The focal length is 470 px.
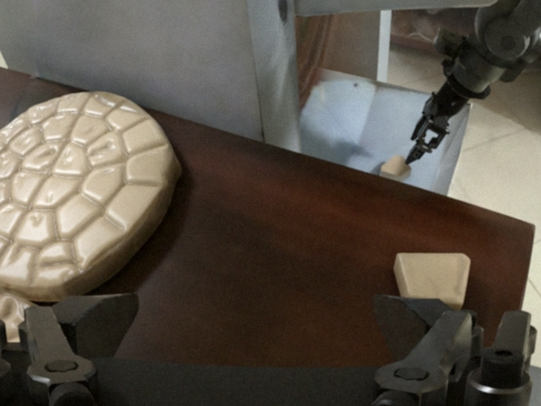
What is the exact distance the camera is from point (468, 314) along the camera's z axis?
9.0cm

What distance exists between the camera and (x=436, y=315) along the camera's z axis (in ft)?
0.383

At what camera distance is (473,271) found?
0.349 metres

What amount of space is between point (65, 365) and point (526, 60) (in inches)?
26.98

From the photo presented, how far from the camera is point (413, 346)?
0.386 feet

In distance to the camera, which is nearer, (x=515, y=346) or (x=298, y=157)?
(x=515, y=346)

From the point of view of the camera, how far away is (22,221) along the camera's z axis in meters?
0.393

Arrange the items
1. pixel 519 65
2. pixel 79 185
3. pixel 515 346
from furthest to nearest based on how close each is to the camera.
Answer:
pixel 519 65
pixel 79 185
pixel 515 346

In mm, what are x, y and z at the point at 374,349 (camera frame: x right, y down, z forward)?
(74, 106, 319)

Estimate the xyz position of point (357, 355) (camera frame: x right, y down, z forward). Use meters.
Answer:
(0.061, 0.110, 0.318)

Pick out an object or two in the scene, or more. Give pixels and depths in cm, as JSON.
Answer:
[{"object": "beige patterned disc", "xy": [122, 170], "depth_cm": 42.4}]

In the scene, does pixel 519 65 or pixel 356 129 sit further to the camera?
pixel 356 129

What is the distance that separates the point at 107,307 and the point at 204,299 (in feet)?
0.754

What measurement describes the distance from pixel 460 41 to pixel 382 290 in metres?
0.452

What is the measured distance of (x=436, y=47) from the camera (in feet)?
2.069

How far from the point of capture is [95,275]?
14.14 inches

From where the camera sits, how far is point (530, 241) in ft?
1.175

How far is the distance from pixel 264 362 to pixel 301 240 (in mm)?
109
